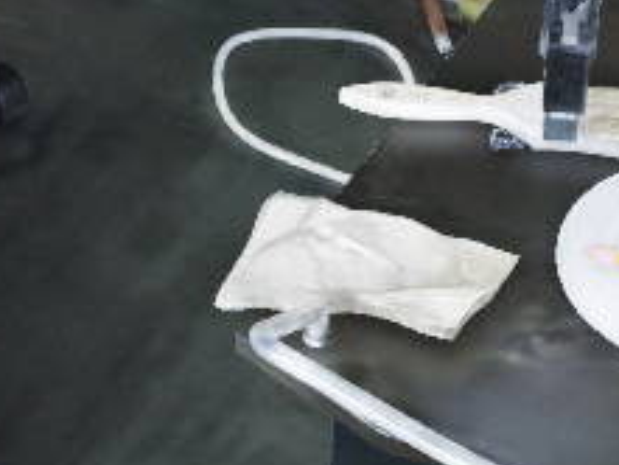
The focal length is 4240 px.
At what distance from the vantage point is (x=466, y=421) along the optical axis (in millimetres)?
2508

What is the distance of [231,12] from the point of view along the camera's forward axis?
3838mm

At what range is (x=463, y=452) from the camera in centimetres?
236.7

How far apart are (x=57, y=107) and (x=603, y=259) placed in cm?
122.7

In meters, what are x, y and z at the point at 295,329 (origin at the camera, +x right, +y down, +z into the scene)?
(-0.008, 0.057, 2.483)

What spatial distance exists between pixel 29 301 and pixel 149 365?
12.5 cm

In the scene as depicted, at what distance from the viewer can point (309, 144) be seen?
3.715 metres

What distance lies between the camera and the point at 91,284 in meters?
3.577

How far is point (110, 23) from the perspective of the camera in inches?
150.37

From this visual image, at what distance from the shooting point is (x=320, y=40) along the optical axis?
3815 mm

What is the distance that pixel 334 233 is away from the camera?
2.605 meters

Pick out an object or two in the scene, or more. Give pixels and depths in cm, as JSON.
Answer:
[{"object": "yellow pencil", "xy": [617, 256], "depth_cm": 258.2}, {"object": "crumpled paper towel", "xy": [365, 264], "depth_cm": 259.2}]

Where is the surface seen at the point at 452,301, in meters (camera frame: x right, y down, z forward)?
(0.086, 0.041, 2.544)
